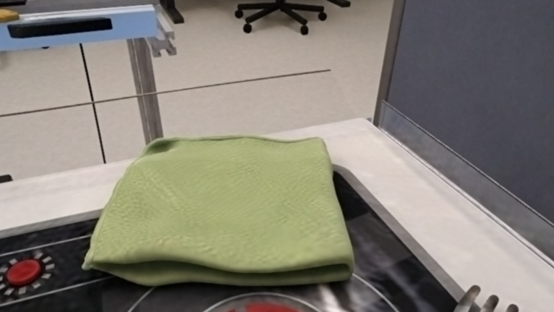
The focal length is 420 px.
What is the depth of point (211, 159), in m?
0.213
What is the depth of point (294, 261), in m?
0.157
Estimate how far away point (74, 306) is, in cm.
15.6
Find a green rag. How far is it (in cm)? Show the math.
Position in the image: (283, 209)
Edges: (102, 210), (341, 210)
Size in pixels = 341 − 102 = 239 px
True size ≈ 10.2 cm
Depth = focal length × true size / size in pixels = 420 × 10.2 / 239 = 17.9 cm
